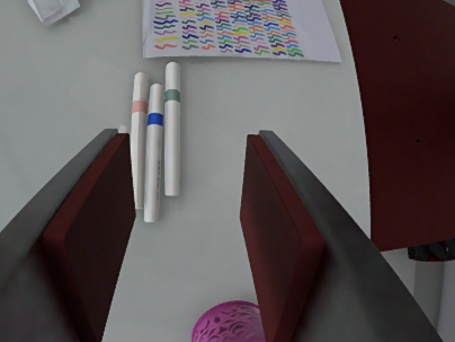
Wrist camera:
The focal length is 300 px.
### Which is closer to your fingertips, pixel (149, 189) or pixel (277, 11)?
pixel (149, 189)

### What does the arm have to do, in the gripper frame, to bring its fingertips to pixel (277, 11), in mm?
95 mm to the right / 74 mm up / 286 mm forward

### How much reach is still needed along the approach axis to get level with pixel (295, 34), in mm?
271 mm

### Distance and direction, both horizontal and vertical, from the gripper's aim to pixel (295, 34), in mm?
113 mm to the right / 48 mm up

